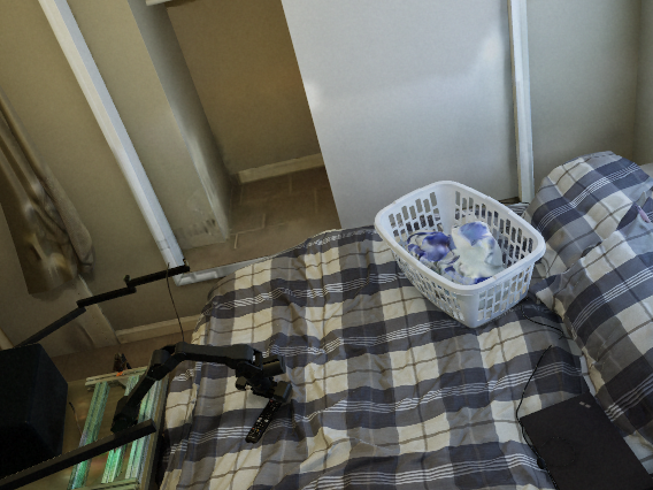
Question: From the viewpoint of this shot, is the white laundry basket at 445,192 under 3.4 m away?
a: Yes
b: No
Answer: a: Yes

Question: Tell me how far into the scene the black remote at 270,407 sits, measured from the camera.
a: 2.17 m
b: 3.41 m
c: 5.38 m
d: 8.47 m
Answer: a: 2.17 m

Question: Need depth of the surface at 582,420 from the camera.
a: 0.88 m
b: 1.90 m
c: 4.12 m
Answer: b: 1.90 m

